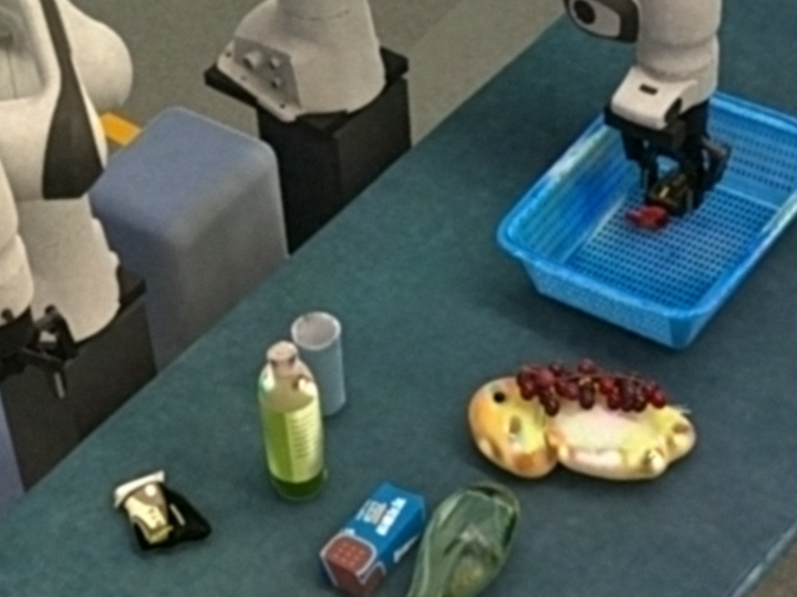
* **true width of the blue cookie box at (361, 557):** 0.2 ft
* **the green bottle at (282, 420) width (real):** 0.2 ft
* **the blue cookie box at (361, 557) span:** 0.4 ft
